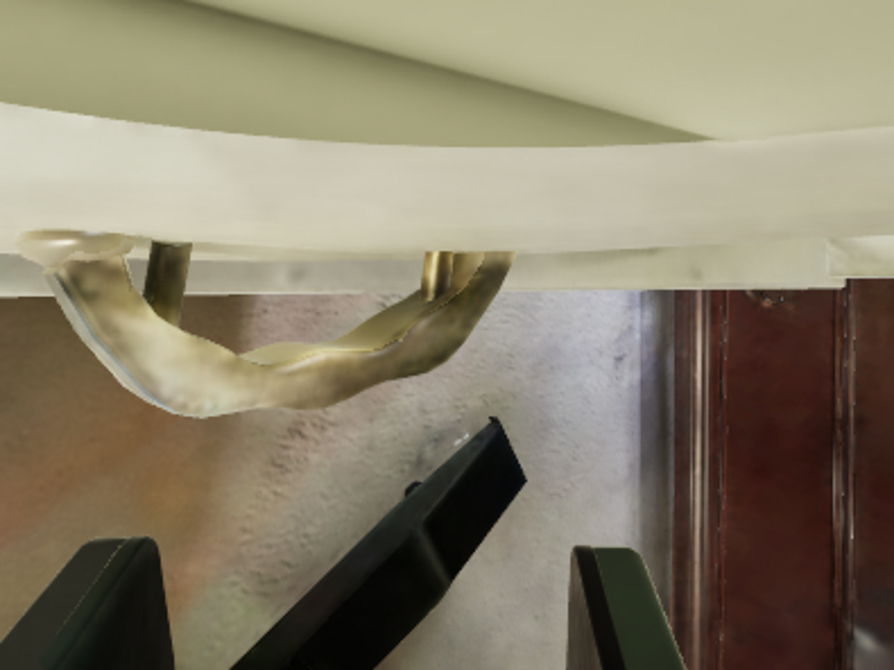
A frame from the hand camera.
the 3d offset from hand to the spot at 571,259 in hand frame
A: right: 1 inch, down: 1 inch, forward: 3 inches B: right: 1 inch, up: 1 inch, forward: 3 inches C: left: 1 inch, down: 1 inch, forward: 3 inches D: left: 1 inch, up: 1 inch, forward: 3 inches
B
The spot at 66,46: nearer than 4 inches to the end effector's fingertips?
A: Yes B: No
A
